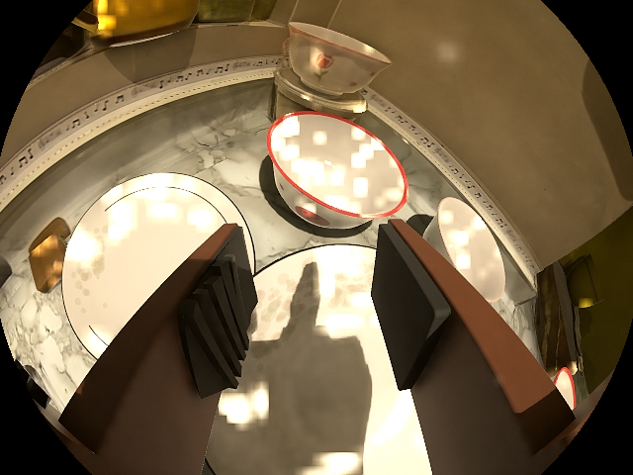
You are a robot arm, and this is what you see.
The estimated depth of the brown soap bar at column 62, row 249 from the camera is 9.1 cm.
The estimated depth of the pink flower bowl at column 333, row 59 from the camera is 14.7 cm.
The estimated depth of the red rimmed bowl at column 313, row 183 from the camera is 20.7 cm.
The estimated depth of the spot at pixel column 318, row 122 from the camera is 19.0 cm.
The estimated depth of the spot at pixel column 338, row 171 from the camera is 22.1 cm.
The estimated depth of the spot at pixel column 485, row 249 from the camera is 20.4 cm.
